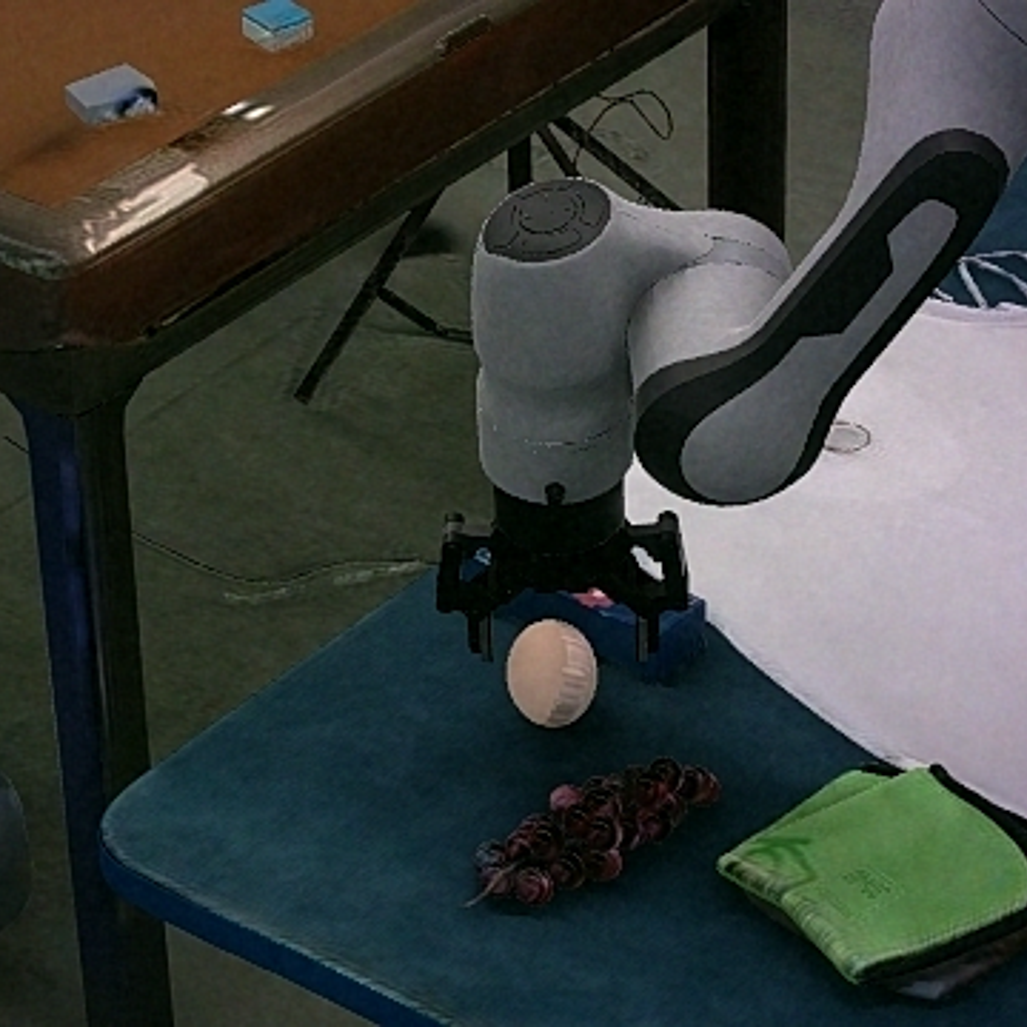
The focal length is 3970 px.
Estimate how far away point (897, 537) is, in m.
2.539
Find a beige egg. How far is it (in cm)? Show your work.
Pixel: (566, 674)
Endpoints: (552, 619), (552, 727)
Span in the image = 727 - 619 = 108 px
Physical span ≈ 6.4 cm
Distance = focal length * physical span / span in the image = 3970 * 6.4 / 108 = 235.3 cm
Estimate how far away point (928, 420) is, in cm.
265.5
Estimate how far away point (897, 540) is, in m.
2.536
